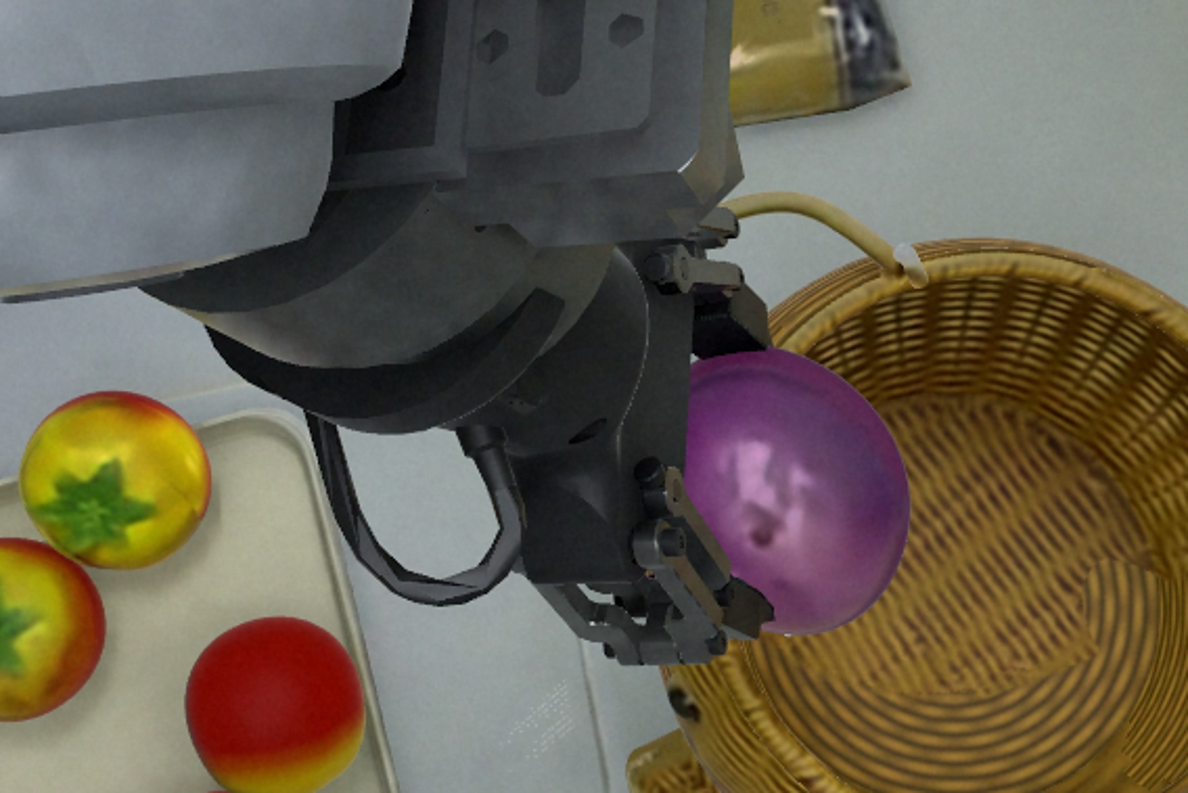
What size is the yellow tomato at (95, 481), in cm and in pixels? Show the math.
Actual size ≈ 7.3 cm
Edges: (19, 481), (211, 481)
Apparent size = 211 - 19 = 192 px
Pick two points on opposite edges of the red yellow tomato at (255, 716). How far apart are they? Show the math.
Actual size ≈ 6.6 cm
Edges: (190, 738), (359, 681)
Apparent size = √((359 - 190)² + (738 - 681)²) = 178 px
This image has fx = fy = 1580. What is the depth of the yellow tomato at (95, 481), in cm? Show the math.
Depth = focal length · actual size / apparent size = 1580 · 7.3 / 192 = 60.1 cm
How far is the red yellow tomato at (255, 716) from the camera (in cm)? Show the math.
Depth = focal length · actual size / apparent size = 1580 · 6.6 / 178 = 58.6 cm
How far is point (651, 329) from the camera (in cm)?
35.4
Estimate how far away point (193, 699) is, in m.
0.59
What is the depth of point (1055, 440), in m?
0.66
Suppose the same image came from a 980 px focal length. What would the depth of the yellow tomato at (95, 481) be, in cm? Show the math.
Depth = focal length · actual size / apparent size = 980 · 7.3 / 192 = 37.3 cm
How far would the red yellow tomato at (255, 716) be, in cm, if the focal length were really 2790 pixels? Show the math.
Depth = focal length · actual size / apparent size = 2790 · 6.6 / 178 = 103.4 cm
